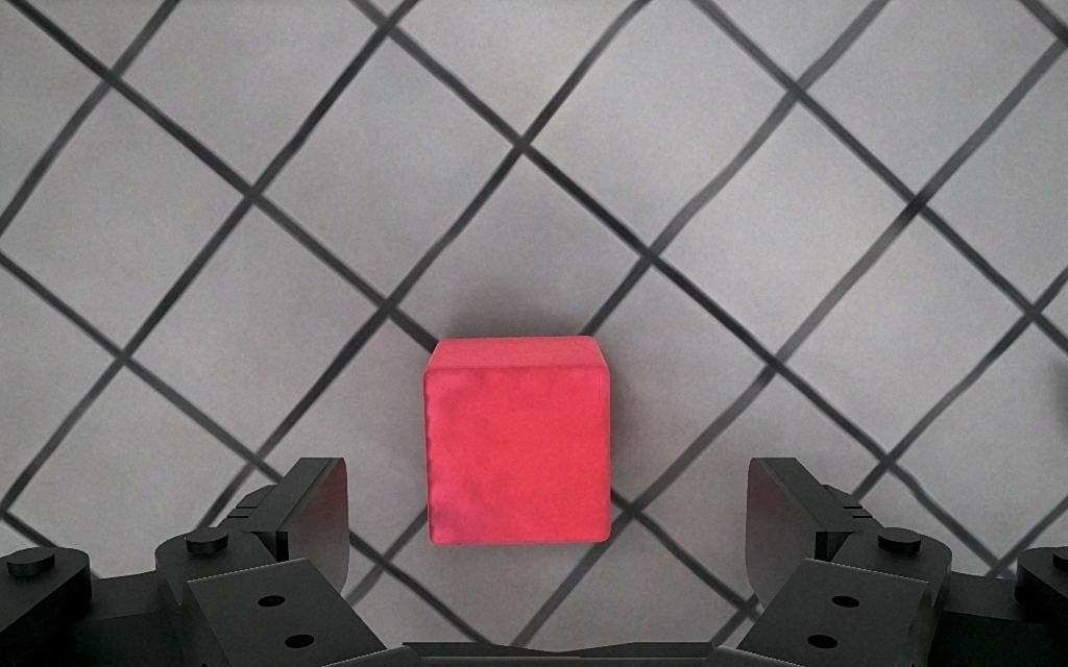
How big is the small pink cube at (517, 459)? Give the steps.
Physical size: about 4.4 cm
Endpoints: (515, 337), (520, 543)
Size in pixels = sqrt((520 - 515)^2 + (543 - 337)^2) = 206 px
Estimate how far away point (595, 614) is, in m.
0.226
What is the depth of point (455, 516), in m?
0.183
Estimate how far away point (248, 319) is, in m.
0.213
